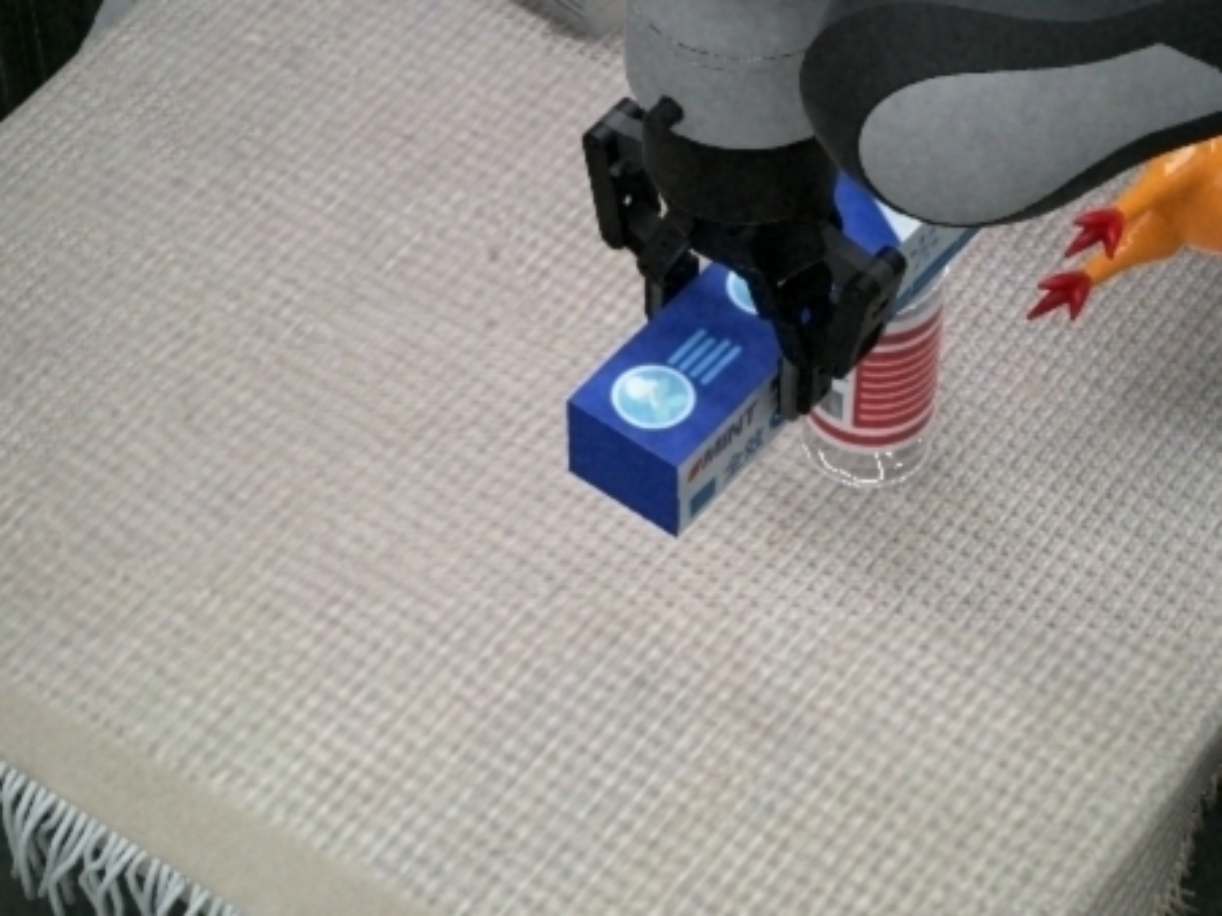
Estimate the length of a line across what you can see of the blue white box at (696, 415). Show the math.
Physical size ≈ 6.9 cm
Opposite edges: (625, 344), (747, 465)
Size in pixels = √((747 - 625)² + (465 - 344)²) = 172 px
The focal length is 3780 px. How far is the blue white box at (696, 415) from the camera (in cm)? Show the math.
Distance = focal length · physical size / size in pixels = 3780 · 6.9 / 172 = 151.6 cm
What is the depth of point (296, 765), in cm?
171.8
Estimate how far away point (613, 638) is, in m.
1.761
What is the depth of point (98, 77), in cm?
200.5
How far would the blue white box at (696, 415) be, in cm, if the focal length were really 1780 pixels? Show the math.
Distance = focal length · physical size / size in pixels = 1780 · 6.9 / 172 = 71.4 cm
